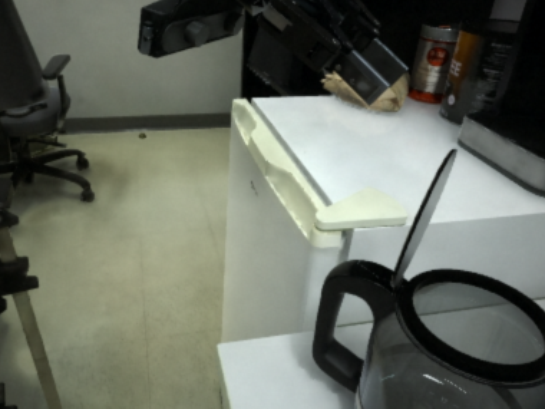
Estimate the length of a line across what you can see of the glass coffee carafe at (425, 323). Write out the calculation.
True span ~ 18.4 cm
Edges: (331, 377), (501, 281)
Apparent span = sqrt((501 - 331)**2 + (377 - 281)**2) = 195 px
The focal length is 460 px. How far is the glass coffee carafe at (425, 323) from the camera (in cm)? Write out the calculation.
Depth = focal length * true span / apparent span = 460 * 18.4 / 195 = 43.4 cm
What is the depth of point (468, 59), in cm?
77.4
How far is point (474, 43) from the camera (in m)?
0.759
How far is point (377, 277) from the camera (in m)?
0.422
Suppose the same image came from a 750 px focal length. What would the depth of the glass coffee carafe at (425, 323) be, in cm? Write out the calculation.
Depth = focal length * true span / apparent span = 750 * 18.4 / 195 = 70.8 cm
